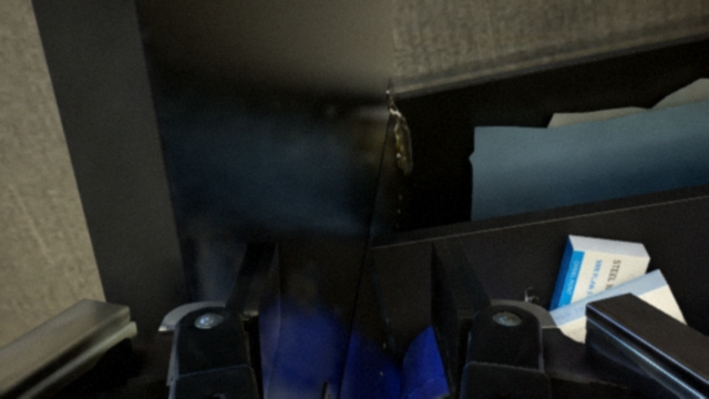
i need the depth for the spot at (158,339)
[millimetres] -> roughly 121 mm
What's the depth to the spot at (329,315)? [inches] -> roughly 13.2 in
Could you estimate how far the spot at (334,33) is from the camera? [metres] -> roughly 0.341 m
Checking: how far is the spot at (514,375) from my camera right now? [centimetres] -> roughly 9.1 cm
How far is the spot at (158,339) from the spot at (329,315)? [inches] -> roughly 8.6 in
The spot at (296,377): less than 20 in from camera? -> yes
